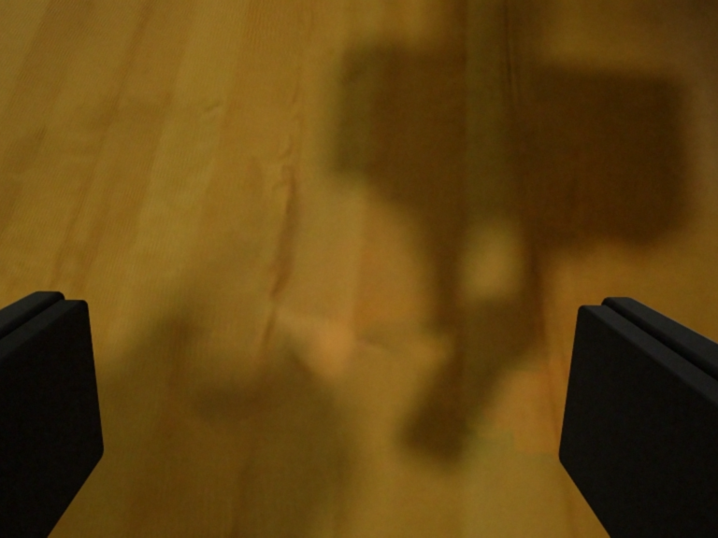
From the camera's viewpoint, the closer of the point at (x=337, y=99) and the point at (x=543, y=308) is the point at (x=543, y=308).
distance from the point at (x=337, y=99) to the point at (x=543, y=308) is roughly 18 cm
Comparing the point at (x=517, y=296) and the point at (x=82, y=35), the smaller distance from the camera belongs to the point at (x=517, y=296).
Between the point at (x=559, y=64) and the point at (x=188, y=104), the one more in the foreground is the point at (x=559, y=64).
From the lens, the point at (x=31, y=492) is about 5 cm away.
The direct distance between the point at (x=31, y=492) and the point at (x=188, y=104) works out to 35 cm.
